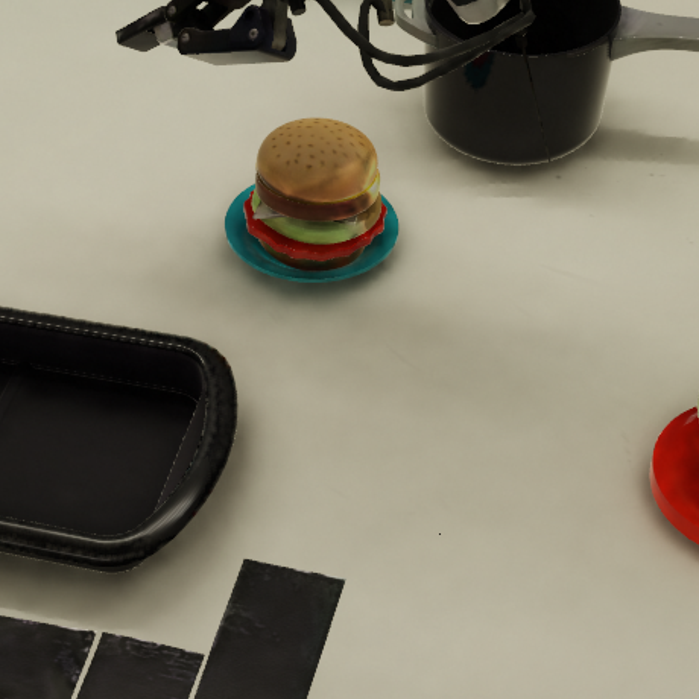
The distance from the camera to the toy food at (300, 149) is 100.3 cm.
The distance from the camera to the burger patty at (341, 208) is 100.6 cm.
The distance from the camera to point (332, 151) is 100.2 cm.
